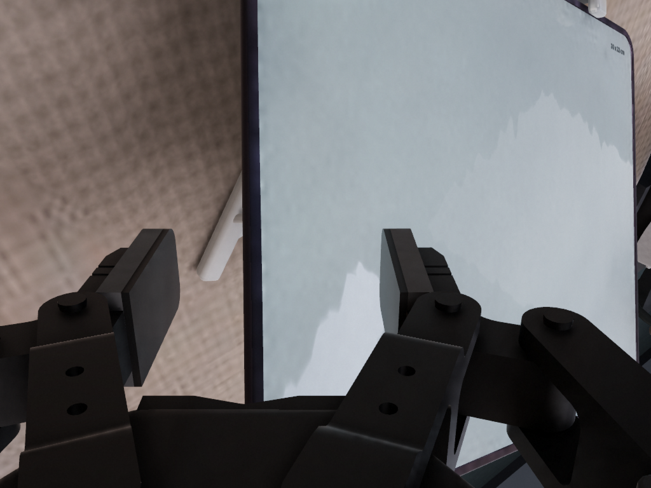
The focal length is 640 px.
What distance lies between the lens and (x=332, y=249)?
21.0 centimetres

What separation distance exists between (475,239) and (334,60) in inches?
4.01

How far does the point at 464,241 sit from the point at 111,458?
0.693ft

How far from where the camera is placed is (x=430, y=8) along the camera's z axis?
249 mm

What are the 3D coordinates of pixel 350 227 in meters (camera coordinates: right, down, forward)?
(0.008, -0.006, 0.216)

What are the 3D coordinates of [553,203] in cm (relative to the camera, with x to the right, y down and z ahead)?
(11.3, -2.0, 31.9)

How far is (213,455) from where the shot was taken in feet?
0.272

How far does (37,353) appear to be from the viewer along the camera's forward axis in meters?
0.094

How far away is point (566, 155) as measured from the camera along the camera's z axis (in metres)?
0.330

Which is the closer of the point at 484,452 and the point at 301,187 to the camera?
the point at 301,187

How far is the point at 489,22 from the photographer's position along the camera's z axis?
27.9 cm

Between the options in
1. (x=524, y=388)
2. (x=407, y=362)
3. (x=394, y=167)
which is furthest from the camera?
(x=394, y=167)

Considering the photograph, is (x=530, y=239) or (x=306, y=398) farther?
(x=530, y=239)

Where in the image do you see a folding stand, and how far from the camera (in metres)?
(218, 250), 0.330 metres

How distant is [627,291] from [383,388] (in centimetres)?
34.5

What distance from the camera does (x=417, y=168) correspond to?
0.242 metres

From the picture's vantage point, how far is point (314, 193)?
0.205 m

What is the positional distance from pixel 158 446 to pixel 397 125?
0.173 metres
